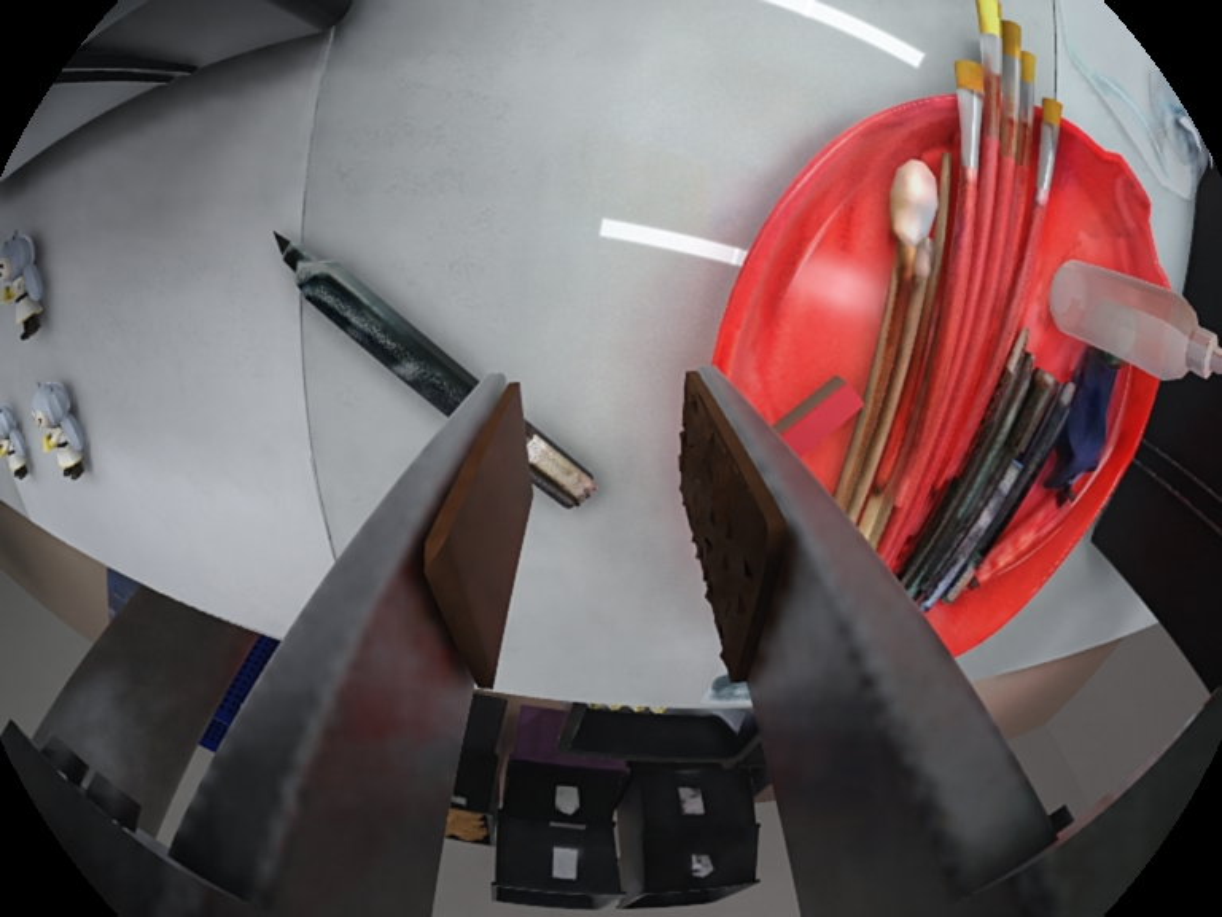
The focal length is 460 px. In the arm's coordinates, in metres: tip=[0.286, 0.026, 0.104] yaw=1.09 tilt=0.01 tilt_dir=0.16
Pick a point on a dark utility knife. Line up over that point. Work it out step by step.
Dark utility knife: pixel (452, 382)
Going straight down, the gripper lands at: (602, 351)
Error right in the picture ≈ -0.047 m
Error up in the picture ≈ -0.004 m
Picture right, in the arm's axes = (cos(yaw), sin(yaw)) = (cos(1.09), sin(1.09)) = (0.462, 0.887)
Picture up, in the arm's axes = (-sin(yaw), cos(yaw)) = (-0.887, 0.462)
Move = error right × picture right + error up × picture up = -0.047 × (0.462, 0.887) + (-0.004) × (-0.887, 0.462) = (-0.018, -0.044) m
Target = tip + move = (0.286, 0.026) + (-0.018, -0.044) = (0.268, -0.018) m
Distance to move = √((-0.018)² + (-0.044)²) = 0.048 m
Lined up before moving (within 0.02 m)? 0.048 ≥ 0.02, so no
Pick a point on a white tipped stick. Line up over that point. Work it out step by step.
White tipped stick: pixel (922, 201)
Going straight down, the gripper lands at: (602, 351)
Error right in the picture ≈ 0.096 m
Error up in the picture ≈ 0.054 m
Picture right, in the arm's axes = (cos(yaw), sin(yaw)) = (cos(1.09), sin(1.09)) = (0.462, 0.887)
Picture up, in the arm's axes = (-sin(yaw), cos(yaw)) = (-0.887, 0.462)
Move = error right × picture right + error up × picture up = 0.096 × (0.462, 0.887) + 0.054 × (-0.887, 0.462) = (-0.004, 0.110) m
Target = tip + move = (0.286, 0.026) + (-0.004, 0.110) = (0.282, 0.136) m
Distance to move = √((-0.004)² + 0.110²) = 0.110 m
Lined up before moving (within 0.02 m)? 0.110 ≥ 0.02, so no
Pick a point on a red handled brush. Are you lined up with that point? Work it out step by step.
Red handled brush: pixel (944, 435)
Going straight down, the gripper lands at: (602, 351)
Error right in the picture ≈ 0.127 m
Error up in the picture ≈ -0.026 m
Picture right, in the arm's axes = (cos(yaw), sin(yaw)) = (cos(1.09), sin(1.09)) = (0.462, 0.887)
Picture up, in the arm's axes = (-sin(yaw), cos(yaw)) = (-0.887, 0.462)
Move = error right × picture right + error up × picture up = 0.127 × (0.462, 0.887) + (-0.026) × (-0.887, 0.462) = (0.082, 0.101) m
Target = tip + move = (0.286, 0.026) + (0.082, 0.101) = (0.368, 0.127) m
Distance to move = √(0.082² + 0.101²) = 0.130 m
Lined up (within 0.02 m)? 0.130 ≥ 0.02, so no
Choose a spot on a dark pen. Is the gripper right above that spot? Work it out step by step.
Dark pen: pixel (1014, 368)
Going straight down, the gripper lands at: (602, 351)
Error right in the picture ≈ 0.164 m
Error up in the picture ≈ 0.002 m
Picture right, in the arm's axes = (cos(yaw), sin(yaw)) = (cos(1.09), sin(1.09)) = (0.462, 0.887)
Picture up, in the arm's axes = (-sin(yaw), cos(yaw)) = (-0.887, 0.462)
Move = error right × picture right + error up × picture up = 0.164 × (0.462, 0.887) + 0.002 × (-0.887, 0.462) = (0.074, 0.146) m
Target = tip + move = (0.286, 0.026) + (0.074, 0.146) = (0.360, 0.172) m
Distance to move = √(0.074² + 0.146²) = 0.164 m
Lined up (within 0.02 m)? 0.164 ≥ 0.02, so no
